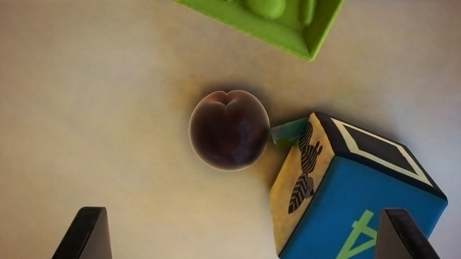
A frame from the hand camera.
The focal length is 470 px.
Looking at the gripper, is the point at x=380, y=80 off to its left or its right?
right

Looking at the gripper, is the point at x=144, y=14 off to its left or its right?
left

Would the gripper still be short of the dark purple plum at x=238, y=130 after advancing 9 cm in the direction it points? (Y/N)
Y

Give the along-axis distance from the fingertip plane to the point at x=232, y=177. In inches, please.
8.0

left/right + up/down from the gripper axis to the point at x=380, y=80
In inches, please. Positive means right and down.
[4.0, 0.5]

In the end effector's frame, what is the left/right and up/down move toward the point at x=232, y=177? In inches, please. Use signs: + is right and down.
[-0.1, 3.5]

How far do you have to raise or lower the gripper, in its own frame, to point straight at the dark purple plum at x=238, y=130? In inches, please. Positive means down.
1.2

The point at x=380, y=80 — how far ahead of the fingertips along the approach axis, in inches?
8.0

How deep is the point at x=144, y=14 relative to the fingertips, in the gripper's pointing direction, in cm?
20.3

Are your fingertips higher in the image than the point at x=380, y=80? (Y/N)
N

